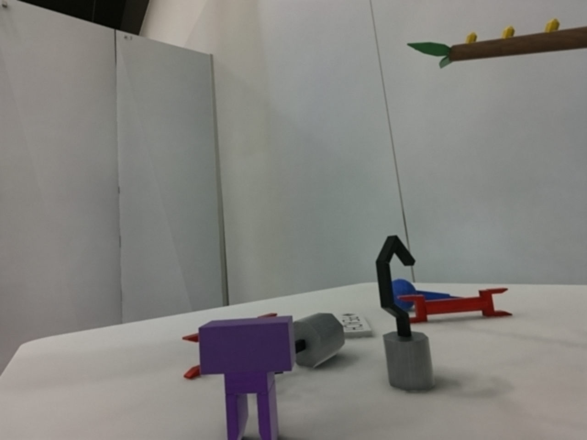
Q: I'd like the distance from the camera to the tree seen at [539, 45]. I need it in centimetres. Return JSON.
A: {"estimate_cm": 15.9}
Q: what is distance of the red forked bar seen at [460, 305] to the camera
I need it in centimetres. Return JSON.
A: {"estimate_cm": 27.5}
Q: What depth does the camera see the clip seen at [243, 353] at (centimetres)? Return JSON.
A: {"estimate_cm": 11.1}
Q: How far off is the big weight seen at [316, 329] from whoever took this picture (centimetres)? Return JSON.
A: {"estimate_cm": 18.8}
